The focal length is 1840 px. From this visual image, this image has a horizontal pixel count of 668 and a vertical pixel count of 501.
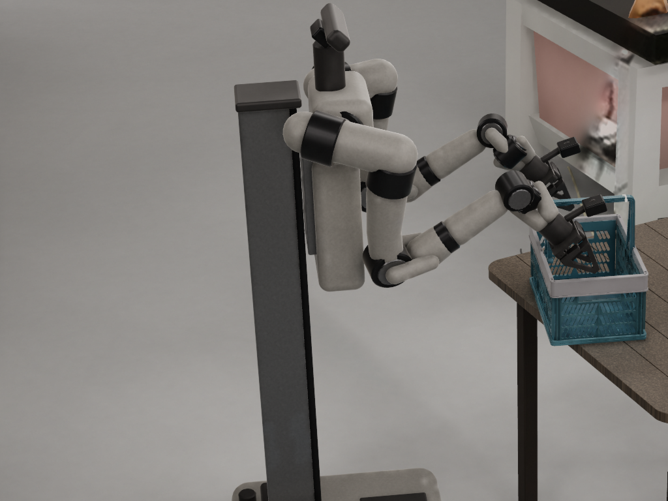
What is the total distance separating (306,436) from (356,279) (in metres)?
0.396

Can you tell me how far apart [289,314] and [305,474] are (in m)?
0.387

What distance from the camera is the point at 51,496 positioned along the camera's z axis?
4.564 metres

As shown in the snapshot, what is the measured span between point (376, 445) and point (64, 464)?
0.800 meters

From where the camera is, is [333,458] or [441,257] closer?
[441,257]

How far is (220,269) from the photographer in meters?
5.661

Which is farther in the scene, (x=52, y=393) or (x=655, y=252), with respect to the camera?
(x=52, y=393)

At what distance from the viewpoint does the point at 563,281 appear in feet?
12.115

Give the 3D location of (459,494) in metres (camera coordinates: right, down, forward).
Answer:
(0.307, 0.597, 4.481)

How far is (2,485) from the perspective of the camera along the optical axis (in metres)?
4.621

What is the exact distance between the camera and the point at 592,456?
15.103ft

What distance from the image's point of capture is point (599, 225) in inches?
155.99

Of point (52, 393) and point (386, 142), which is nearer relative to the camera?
point (386, 142)

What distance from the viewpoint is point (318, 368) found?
5073mm

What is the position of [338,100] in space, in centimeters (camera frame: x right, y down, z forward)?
(0.8, -28.6, 351.1)

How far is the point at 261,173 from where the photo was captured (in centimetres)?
359.5

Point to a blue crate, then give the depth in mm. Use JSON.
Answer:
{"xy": [616, 295], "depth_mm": 3938}

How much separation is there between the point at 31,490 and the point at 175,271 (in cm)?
122.6
